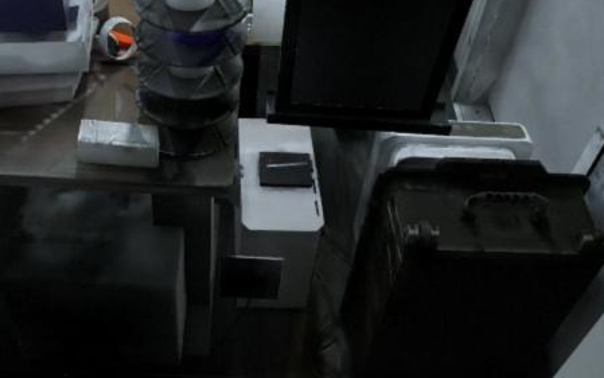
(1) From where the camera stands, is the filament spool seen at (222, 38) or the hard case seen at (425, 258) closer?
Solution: Going with the filament spool.
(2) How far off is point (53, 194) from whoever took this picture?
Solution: Depth: 5.5 ft.
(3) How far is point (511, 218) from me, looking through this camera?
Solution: About 4.9 ft from the camera.
